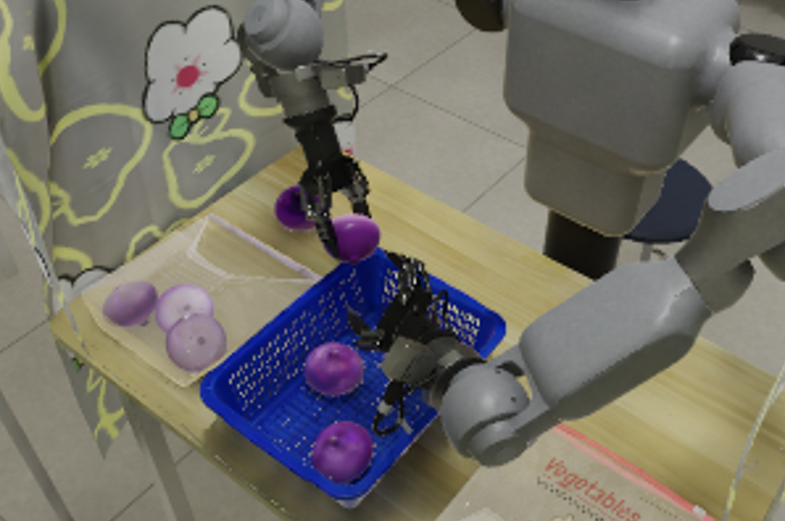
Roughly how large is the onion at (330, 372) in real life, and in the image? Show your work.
Real span ~ 7.5 cm
Opposite edges: (314, 389), (354, 350)
Span in the image = sqrt((354 - 314)**2 + (389 - 350)**2) = 56 px
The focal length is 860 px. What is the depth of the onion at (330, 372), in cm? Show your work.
Depth = focal length * real span / span in the image = 860 * 7.5 / 56 = 115.2 cm
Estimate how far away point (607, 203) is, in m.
1.297
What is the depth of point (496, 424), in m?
0.851
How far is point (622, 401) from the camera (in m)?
1.216
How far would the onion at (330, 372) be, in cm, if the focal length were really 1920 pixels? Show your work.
Depth = focal length * real span / span in the image = 1920 * 7.5 / 56 = 257.1 cm
